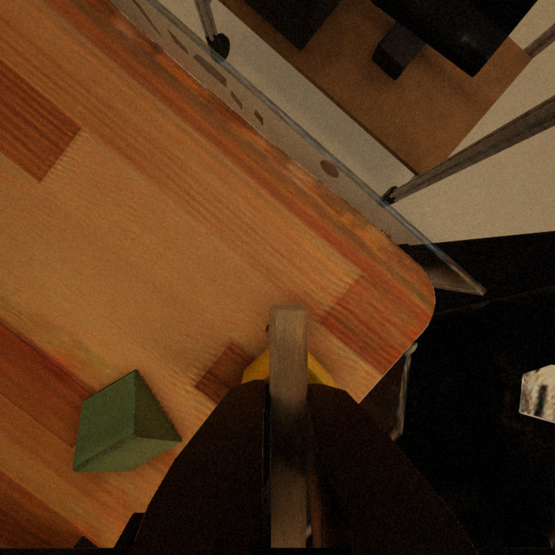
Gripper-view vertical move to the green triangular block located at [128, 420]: Down
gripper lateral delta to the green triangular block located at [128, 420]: Left: 6.2 centimetres
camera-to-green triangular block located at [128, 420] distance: 10.2 centimetres
